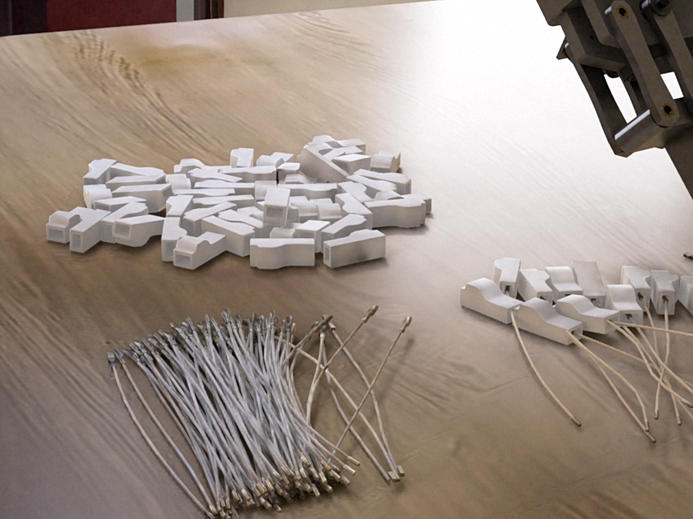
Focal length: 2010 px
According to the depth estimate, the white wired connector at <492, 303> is 78cm from the camera.
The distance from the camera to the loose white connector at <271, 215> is 85cm.
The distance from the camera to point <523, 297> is 81cm.
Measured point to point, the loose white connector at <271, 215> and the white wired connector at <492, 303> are 12cm apart.
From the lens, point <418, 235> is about 87cm away.
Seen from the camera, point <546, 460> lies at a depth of 67cm.
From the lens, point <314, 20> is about 122cm away.
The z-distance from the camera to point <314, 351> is 76cm.
